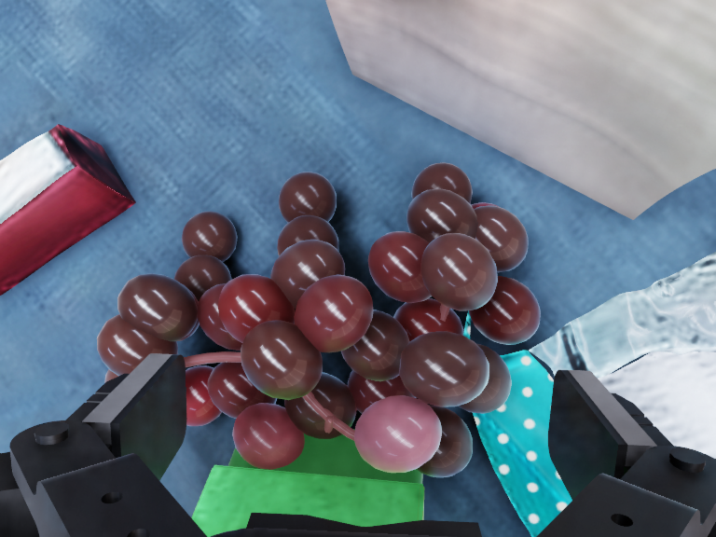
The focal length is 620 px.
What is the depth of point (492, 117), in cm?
19.7
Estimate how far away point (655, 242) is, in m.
0.207
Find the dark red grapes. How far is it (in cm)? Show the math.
Pixel: (417, 266)
Opposite edges: (117, 305), (539, 324)
Size in pixels = sqrt((539 - 117)**2 + (324 - 305)**2) = 422 px
Physical size ~ 11.9 cm
Distance from the camera = focal length * physical size / size in pixels = 620 * 11.9 / 422 = 17.5 cm
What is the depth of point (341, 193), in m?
0.224
